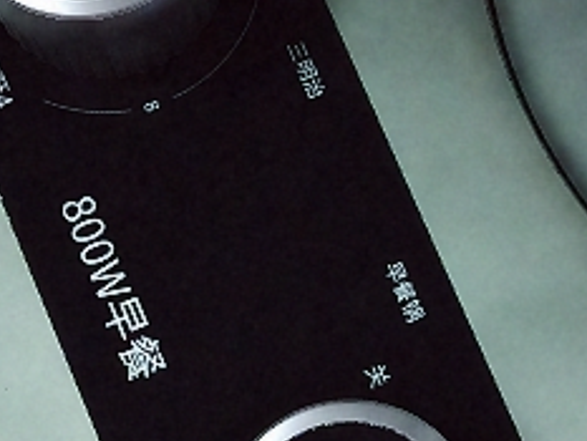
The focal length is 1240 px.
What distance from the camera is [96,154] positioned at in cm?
17.3

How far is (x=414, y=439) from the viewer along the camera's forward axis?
5.75 inches

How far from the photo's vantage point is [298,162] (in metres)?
0.173

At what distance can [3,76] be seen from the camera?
176 mm

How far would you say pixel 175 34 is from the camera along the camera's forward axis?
170 mm

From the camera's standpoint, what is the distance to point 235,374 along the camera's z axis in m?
0.166

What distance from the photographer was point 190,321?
0.552ft

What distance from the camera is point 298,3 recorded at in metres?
0.178

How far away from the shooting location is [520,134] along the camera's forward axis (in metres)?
0.173
